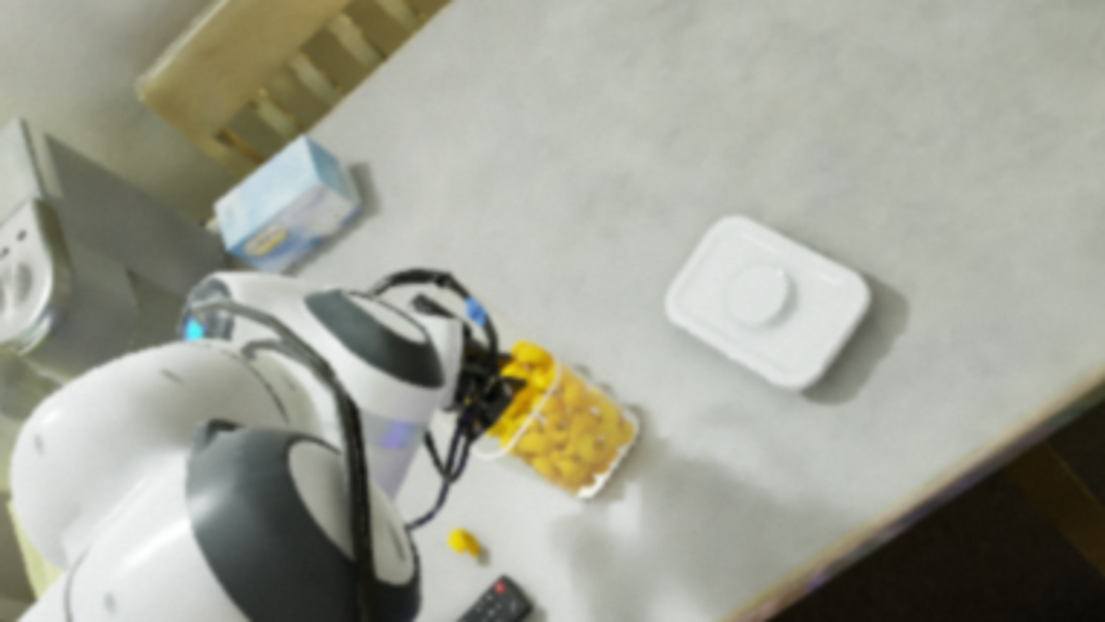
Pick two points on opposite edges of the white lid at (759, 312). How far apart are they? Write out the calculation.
Real size ≈ 10.5 cm
Opposite edges: (733, 358), (799, 246)
Size in the image = √((799 − 733)² + (358 − 246)²) = 130 px
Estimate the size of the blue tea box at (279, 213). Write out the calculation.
Real size ≈ 15.1 cm
Opposite edges: (231, 252), (343, 164)
Size in the image = √((343 − 231)² + (252 − 164)²) = 142 px
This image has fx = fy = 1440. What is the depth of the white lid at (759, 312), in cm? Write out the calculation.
Depth = focal length × real size / size in the image = 1440 × 10.5 / 130 = 116.3 cm
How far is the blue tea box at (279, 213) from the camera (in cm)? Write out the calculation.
Depth = focal length × real size / size in the image = 1440 × 15.1 / 142 = 153.1 cm
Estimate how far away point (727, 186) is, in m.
1.265
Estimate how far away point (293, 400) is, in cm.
71.0
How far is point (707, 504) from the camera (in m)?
1.180
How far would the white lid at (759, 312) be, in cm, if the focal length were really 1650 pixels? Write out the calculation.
Depth = focal length × real size / size in the image = 1650 × 10.5 / 130 = 133.3 cm
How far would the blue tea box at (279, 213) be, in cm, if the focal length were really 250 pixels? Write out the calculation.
Depth = focal length × real size / size in the image = 250 × 15.1 / 142 = 26.6 cm
